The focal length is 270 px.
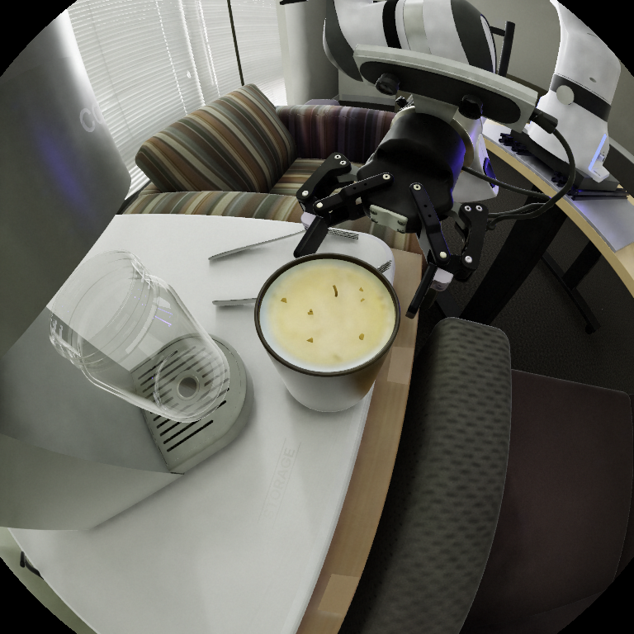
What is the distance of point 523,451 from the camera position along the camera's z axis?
371 mm

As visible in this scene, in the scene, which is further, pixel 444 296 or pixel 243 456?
pixel 444 296

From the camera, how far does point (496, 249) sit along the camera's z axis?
1.212m

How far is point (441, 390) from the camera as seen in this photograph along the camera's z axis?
29.8 cm

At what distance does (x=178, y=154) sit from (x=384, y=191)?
623mm

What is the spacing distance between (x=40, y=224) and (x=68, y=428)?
0.393ft

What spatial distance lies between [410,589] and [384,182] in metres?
0.387

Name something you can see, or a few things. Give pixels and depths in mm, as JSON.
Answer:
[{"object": "drip tray grate", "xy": [161, 439], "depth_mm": 187}, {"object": "dark brown tapered cup", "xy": [309, 335], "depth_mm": 159}, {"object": "clear glass jar", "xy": [125, 307], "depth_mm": 101}, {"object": "coffee maker drip tray", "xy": [182, 462], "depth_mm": 177}]

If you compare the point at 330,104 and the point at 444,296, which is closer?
the point at 444,296

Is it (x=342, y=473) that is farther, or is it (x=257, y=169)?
(x=257, y=169)

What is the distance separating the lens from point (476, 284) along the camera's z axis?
1.097 meters

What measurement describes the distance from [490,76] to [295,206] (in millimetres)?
394

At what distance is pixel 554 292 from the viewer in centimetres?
105.3

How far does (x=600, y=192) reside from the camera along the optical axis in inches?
10.34

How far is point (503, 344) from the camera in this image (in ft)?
1.038

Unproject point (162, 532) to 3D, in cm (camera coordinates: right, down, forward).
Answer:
(-13.9, 19.4, 16.4)

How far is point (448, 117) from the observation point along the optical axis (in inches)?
6.48

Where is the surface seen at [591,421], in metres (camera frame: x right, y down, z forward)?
(0.630, 0.240, 0.367)
